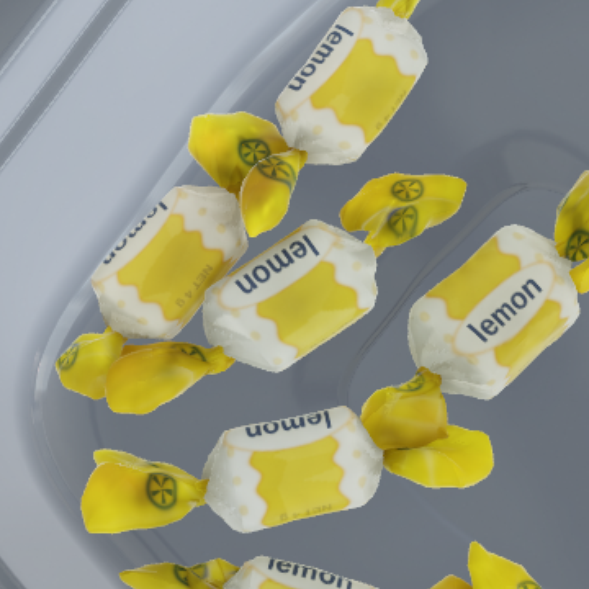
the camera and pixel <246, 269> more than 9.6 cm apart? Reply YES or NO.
YES
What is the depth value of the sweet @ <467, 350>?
The camera is separated from the sweet @ <467, 350> by 21.1 cm.
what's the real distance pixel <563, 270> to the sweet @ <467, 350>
A string stretched from pixel <563, 270> to the sweet @ <467, 350> would measure 1.9 cm.
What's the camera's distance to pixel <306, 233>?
The distance between the lens and pixel <306, 233> is 21.8 cm.
